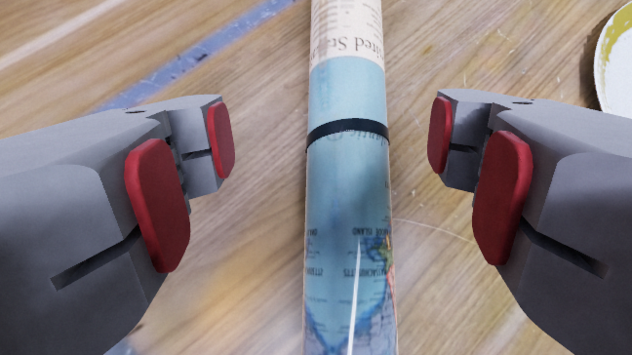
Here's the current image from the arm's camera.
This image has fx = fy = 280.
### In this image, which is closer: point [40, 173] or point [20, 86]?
Going with point [40, 173].

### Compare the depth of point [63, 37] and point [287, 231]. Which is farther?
Looks like point [63, 37].

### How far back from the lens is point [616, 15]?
The camera is 0.270 meters from point [616, 15].

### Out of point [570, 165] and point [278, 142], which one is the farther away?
That would be point [278, 142].

